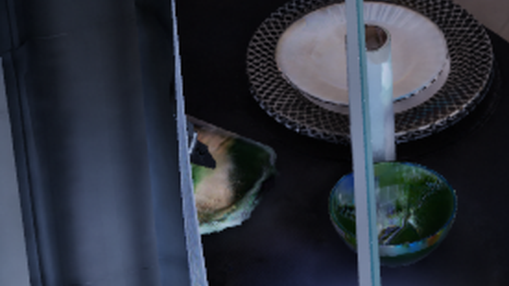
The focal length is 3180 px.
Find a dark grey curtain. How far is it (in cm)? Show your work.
Location: (80, 196)
Edge pixels: (18, 93), (141, 81)
Size in the image = sqrt((141 - 18)**2 + (93 - 81)**2) = 124 px
Real size ~ 11.3 cm
Distance = focal length * real size / size in the image = 3180 * 11.3 / 124 = 289.8 cm
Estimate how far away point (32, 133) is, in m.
2.855
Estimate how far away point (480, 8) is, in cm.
492.2
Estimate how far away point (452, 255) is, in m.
3.361
